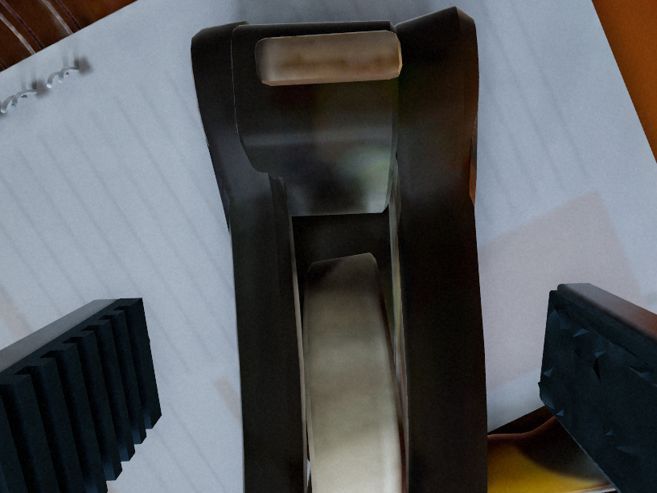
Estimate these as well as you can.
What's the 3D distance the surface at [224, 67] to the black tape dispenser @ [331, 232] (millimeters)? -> approx. 49 mm
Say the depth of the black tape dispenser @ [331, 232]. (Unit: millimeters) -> approx. 101 mm
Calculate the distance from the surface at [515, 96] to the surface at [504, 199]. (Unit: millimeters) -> approx. 28 mm
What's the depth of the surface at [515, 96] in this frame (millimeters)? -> approx. 106 mm
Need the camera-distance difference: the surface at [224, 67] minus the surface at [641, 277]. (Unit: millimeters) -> approx. -50 mm
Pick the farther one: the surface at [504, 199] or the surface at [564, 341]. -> the surface at [504, 199]
